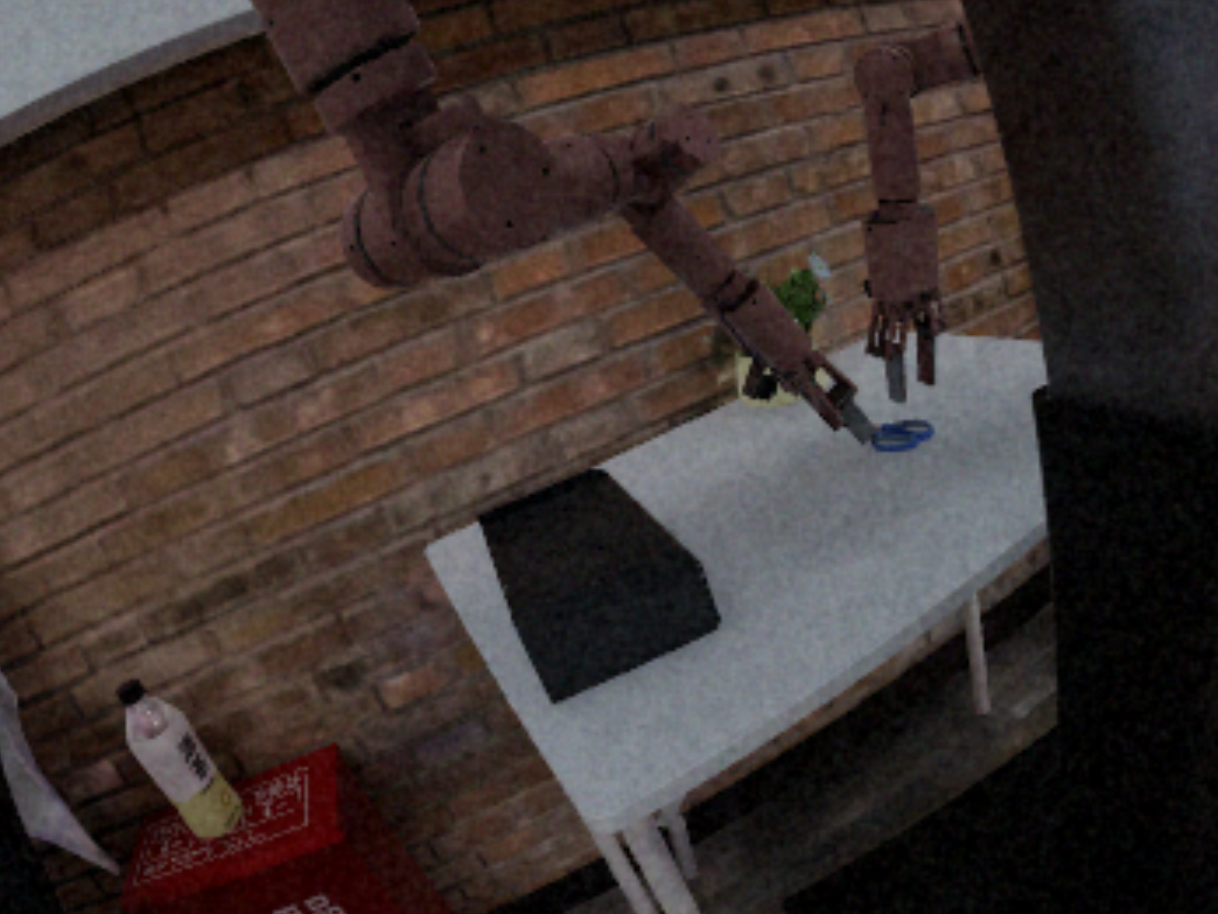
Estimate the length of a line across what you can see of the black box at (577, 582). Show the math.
Actual size: about 14.2 cm
Endpoints: (511, 612), (678, 538)
Size in pixels = sqrt((678 - 511)^2 + (612 - 538)^2) = 183 px
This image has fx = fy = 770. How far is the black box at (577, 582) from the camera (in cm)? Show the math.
Distance from the camera = focal length * actual size / size in pixels = 770 * 14.2 / 183 = 59.7 cm
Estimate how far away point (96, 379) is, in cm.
79.9
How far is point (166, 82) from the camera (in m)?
0.774
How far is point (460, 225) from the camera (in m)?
0.342
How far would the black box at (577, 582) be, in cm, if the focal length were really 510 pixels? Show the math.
Distance from the camera = focal length * actual size / size in pixels = 510 * 14.2 / 183 = 39.6 cm
